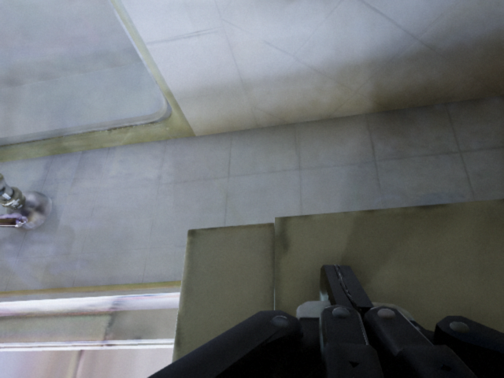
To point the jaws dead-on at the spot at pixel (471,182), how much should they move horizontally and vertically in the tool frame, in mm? Shift 240 mm to the right and 27 mm down.
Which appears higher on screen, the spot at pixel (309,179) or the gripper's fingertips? In the picture, the spot at pixel (309,179) appears higher than the gripper's fingertips.
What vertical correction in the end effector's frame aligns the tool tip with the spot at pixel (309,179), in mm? The up/down move of the end effector in its own frame that lines it up with the spot at pixel (309,179) is 34 mm down.
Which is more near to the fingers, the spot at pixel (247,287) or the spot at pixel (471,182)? It's the spot at pixel (247,287) that's closer.
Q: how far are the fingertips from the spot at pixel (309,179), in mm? It measures 425 mm.
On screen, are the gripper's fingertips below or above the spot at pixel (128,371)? In the camera image, the gripper's fingertips are above the spot at pixel (128,371).
